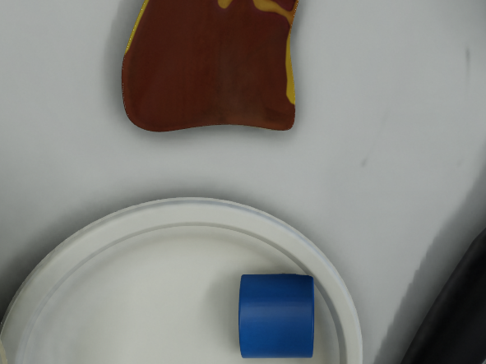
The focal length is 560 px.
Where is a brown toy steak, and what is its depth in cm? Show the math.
Position in the image: (178, 64)
Endpoints: (141, 7), (296, 7)
Span in the image = 296 - 141 = 155 px
True span ≈ 5.5 cm
Depth = focal length · true span / span in the image = 560 · 5.5 / 155 = 19.9 cm
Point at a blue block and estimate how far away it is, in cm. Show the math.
Position in the image: (276, 304)
Endpoints: (276, 273), (276, 358)
Span in the image = 358 - 273 = 85 px
True span ≈ 3.4 cm
Depth = focal length · true span / span in the image = 560 · 3.4 / 85 = 22.4 cm
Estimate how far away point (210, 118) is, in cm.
20.6
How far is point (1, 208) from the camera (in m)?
0.209
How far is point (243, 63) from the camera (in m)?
0.203
